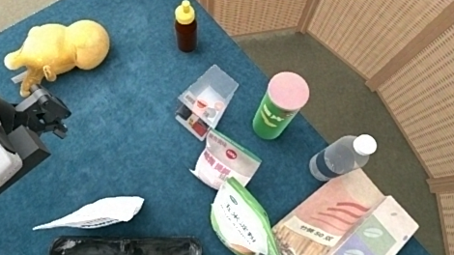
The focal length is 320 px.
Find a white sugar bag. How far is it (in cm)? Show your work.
Pixel: (119, 212)
Endpoints: (32, 229), (141, 203)
Span in pixels = √((141 - 32)² + (229 - 203)²) = 112 px
True span ≈ 18.4 cm
Distance from the camera = focal length × true span / span in pixels = 320 × 18.4 / 112 = 52.6 cm
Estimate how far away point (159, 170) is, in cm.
69.6
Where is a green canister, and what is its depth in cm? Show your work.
Pixel: (269, 128)
Endpoints: (258, 110), (285, 125)
Span in pixels = √((285 - 258)² + (125 - 110)²) = 31 px
True span ≈ 6.3 cm
Distance from the camera = focal length × true span / span in pixels = 320 × 6.3 / 31 = 65.0 cm
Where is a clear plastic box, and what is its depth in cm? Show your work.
Pixel: (199, 105)
Endpoints: (184, 126), (228, 76)
Span in pixels = √((228 - 184)² + (126 - 76)²) = 67 px
True span ≈ 15.2 cm
Distance from the camera = focal length × true span / span in pixels = 320 × 15.2 / 67 = 72.6 cm
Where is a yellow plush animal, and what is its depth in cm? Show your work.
Pixel: (67, 49)
Endpoints: (45, 25), (65, 71)
Span in pixels = √((65 - 45)² + (71 - 25)²) = 50 px
True span ≈ 11.2 cm
Distance from the camera = focal length × true span / span in pixels = 320 × 11.2 / 50 = 71.7 cm
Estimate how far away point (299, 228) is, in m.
0.628
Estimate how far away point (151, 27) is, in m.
0.848
